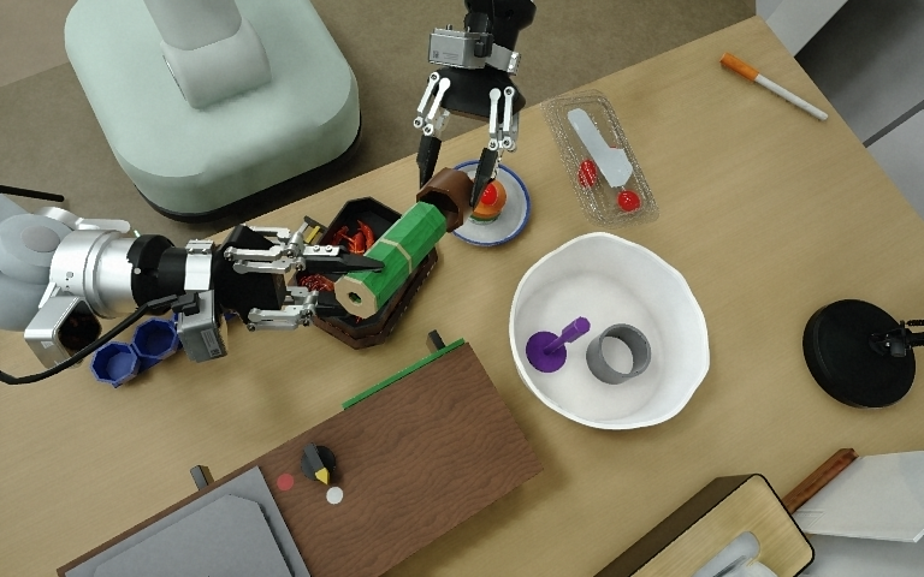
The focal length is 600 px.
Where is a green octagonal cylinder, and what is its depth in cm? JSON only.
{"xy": [395, 244], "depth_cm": 50.0}
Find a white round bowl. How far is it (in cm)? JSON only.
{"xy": [673, 326], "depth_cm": 74.0}
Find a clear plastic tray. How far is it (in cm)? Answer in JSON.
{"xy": [598, 159], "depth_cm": 80.5}
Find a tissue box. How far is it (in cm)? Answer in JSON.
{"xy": [711, 500], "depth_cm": 65.6}
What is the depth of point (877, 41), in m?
1.384
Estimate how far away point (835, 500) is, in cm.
66.1
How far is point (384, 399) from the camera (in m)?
0.599
